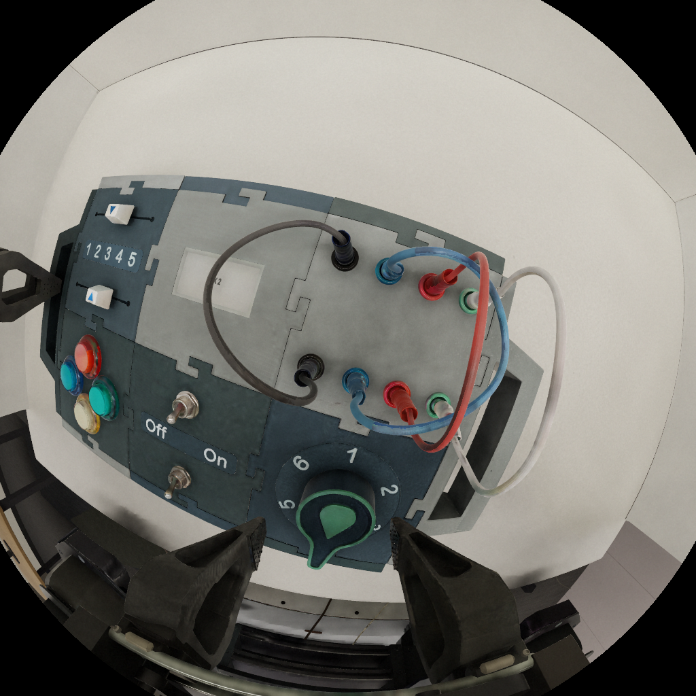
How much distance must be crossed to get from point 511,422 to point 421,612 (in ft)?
0.373

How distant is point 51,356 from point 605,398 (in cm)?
58.9

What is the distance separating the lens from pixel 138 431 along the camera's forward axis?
0.468ft

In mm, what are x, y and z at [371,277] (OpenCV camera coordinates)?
(12, -35, 132)

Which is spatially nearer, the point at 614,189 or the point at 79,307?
the point at 79,307

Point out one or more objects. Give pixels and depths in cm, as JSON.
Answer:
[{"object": "white cable", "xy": [542, 440], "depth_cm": 4.9}, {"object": "dark gray cable", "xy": [209, 288], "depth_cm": 7.0}, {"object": "blue cable", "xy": [414, 429], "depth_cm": 7.3}, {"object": "red cable", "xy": [447, 435], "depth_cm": 6.0}]

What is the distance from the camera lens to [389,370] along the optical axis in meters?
0.136

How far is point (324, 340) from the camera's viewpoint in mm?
135

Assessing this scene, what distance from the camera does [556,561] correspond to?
24.9cm

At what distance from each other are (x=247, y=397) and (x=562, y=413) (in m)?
0.301

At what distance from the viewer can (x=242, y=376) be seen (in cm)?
6.2

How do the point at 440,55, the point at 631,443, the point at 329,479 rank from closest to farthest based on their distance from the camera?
the point at 329,479 < the point at 440,55 < the point at 631,443

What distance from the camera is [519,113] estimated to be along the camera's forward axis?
195mm

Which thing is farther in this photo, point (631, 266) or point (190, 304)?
point (631, 266)

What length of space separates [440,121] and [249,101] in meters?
0.205

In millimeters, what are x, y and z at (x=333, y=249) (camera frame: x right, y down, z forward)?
(-7, -50, 131)

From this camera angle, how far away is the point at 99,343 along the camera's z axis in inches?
5.42

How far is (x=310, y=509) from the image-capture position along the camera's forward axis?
0.402 ft
